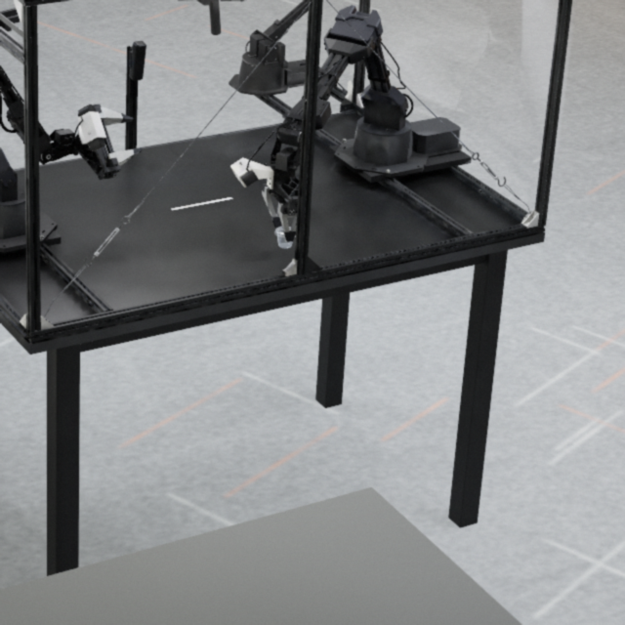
Checking the spot at (69, 268) against the spot at (430, 577), the one with less depth is the spot at (430, 577).
Weighing the spot at (205, 543) against the spot at (310, 81) for camera distance, the nearer is the spot at (205, 543).
In the real scene, the spot at (430, 577) and the spot at (310, 81) are separated by 1.7 metres, point to point.
